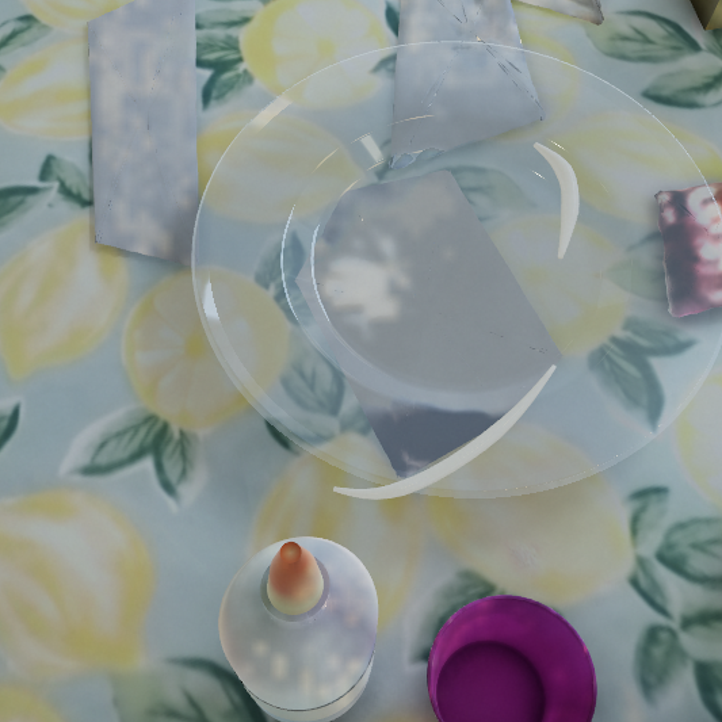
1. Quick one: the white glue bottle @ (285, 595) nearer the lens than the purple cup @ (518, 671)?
yep
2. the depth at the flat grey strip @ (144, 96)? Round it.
0.47 m
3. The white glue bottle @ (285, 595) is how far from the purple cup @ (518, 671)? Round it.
0.15 m
